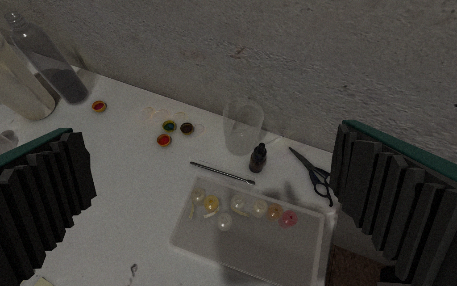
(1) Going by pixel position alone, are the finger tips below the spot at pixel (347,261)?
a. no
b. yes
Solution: a.
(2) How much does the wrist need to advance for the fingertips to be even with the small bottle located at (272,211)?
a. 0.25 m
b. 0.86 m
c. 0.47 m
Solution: a.
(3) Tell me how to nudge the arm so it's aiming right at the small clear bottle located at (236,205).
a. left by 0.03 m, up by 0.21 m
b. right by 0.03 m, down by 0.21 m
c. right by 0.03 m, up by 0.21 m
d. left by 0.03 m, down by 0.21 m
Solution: b.
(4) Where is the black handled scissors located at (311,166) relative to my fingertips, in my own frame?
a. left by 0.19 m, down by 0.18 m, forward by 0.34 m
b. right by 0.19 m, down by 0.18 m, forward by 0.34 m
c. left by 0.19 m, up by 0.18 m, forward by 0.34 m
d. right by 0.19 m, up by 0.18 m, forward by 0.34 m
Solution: b.
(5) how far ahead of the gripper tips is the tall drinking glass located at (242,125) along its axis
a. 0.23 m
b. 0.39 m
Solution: b.
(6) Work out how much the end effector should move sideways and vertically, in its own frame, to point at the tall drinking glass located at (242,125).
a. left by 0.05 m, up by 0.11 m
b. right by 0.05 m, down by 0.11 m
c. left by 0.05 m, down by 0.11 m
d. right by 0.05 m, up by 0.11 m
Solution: b.
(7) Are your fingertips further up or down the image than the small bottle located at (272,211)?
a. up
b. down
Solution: a.
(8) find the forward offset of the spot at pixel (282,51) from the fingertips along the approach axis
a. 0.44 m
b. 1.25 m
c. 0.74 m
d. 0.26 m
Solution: d.
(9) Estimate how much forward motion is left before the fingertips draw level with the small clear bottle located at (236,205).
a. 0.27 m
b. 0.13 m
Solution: a.
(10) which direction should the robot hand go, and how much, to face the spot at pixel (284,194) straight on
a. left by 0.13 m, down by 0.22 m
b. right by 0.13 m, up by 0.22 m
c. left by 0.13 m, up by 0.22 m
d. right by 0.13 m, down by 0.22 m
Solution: d.
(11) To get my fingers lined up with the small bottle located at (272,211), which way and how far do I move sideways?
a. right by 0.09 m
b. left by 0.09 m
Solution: a.
